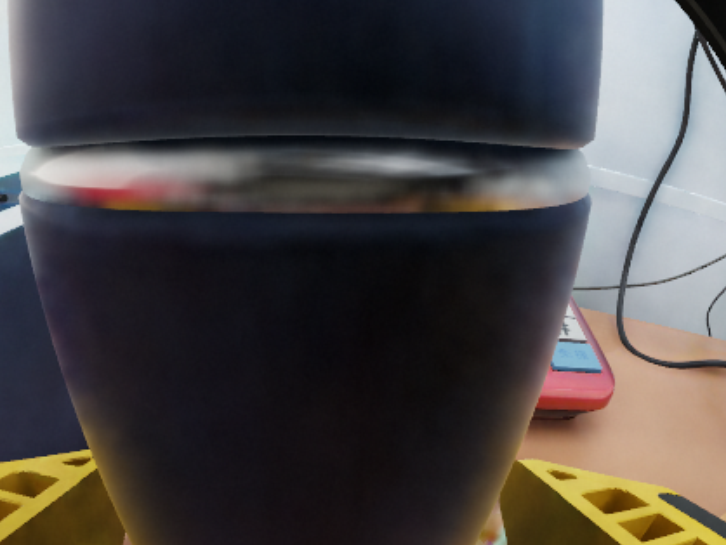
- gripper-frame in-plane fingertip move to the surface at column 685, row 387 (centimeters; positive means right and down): [25.9, 6.8]
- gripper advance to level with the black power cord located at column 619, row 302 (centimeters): 21.5
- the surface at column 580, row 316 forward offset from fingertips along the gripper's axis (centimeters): 14.6
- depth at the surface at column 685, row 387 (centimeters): 22.8
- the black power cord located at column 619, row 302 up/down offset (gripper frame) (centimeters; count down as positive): 4.3
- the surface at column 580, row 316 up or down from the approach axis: down
